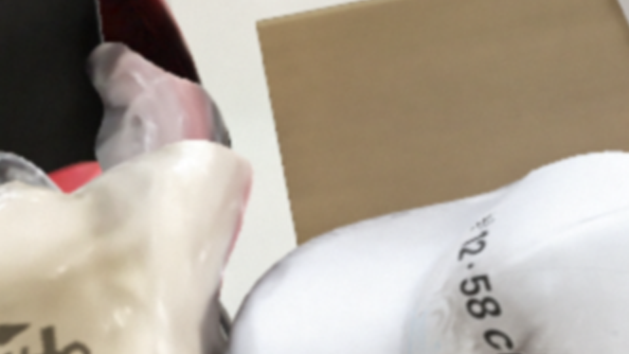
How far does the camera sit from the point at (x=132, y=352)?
22.8 inches
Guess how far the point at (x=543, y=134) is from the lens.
30.3 inches
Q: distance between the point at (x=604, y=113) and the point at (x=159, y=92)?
8.5 inches
